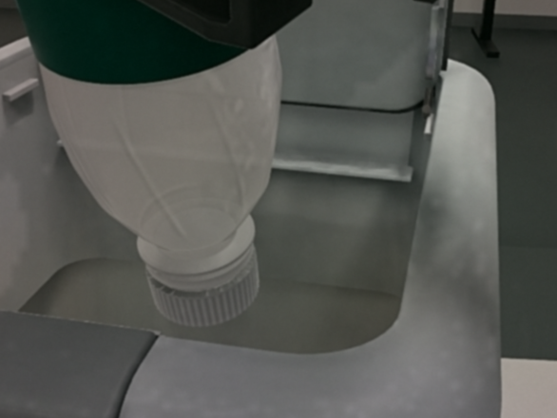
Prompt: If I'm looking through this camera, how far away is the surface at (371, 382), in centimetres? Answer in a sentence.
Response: In this image, the depth of the surface at (371, 382) is roughly 13.5 cm.

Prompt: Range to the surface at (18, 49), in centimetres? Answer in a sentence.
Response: The surface at (18, 49) sits 32.3 cm from the camera.

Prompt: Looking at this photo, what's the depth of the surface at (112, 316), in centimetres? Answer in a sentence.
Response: The distance from the camera to the surface at (112, 316) is 39.8 cm.

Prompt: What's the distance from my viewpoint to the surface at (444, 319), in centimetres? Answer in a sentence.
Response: Looking through the camera, the surface at (444, 319) is about 15.2 cm away.

